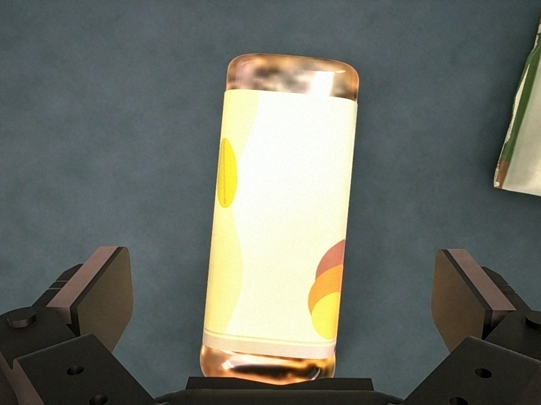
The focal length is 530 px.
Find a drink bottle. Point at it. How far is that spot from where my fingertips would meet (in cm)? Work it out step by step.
Where the fingertips would meet: pixel (282, 270), depth ≈ 15.5 cm
Drink bottle: pixel (280, 310), depth ≈ 21.8 cm
Ahead = object depth - fingertip depth = 21.8 - 15.5 = 6.3 cm
Right of the fingertips ≈ -0.1 cm
Down from the fingertips ≈ 2.5 cm
Straight-line distance = sqrt(ahead^2 + right^2 + down^2) = sqrt(6.3^2 + (-0.1)^2 + 2.5^2) = 6.8 cm
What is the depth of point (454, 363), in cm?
8.2
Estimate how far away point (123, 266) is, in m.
0.142
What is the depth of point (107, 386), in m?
0.076
